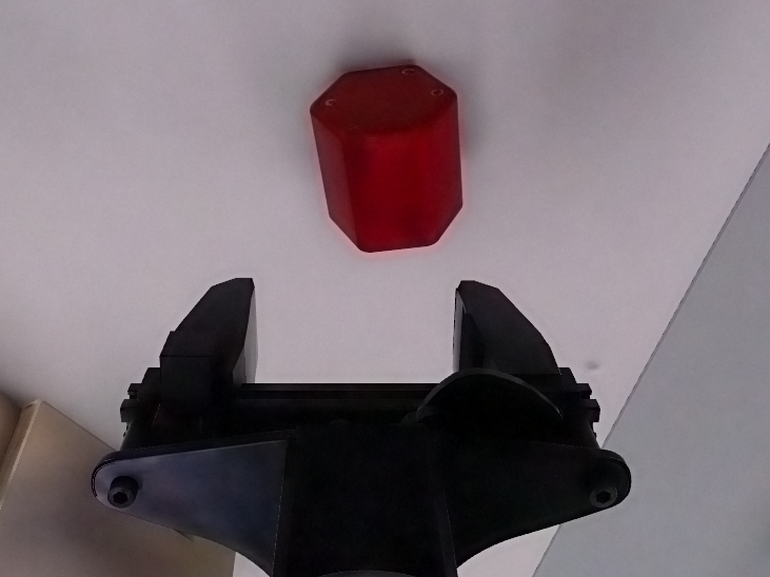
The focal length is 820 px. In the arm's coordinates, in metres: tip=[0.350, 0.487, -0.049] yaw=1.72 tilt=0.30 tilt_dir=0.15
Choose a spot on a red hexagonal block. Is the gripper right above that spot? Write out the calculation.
Red hexagonal block: at (388, 144)
Where the gripper would land: (355, 236)
Offset right in the image: about 0.008 m
Offset up in the image: about 0.033 m
Image right, in the arm's axes = (cos(yaw), sin(yaw)) = (cos(1.72), sin(1.72)) = (-0.149, 0.989)
Image up, in the arm's axes = (-sin(yaw), cos(yaw)) = (-0.989, -0.149)
Move = offset right * image right + offset up * image up = 0.008 * (-0.149, 0.989) + 0.033 * (-0.989, -0.149) = (-0.034, 0.003) m
Goal = tip + move = (0.350, 0.487) + (-0.034, 0.003) = (0.316, 0.490) m
Length of the move = sqrt((-0.034)^2 + 0.003^2) = 0.034 m
Lined up (within 0.02 m)? 0.034 >= 0.02, so no
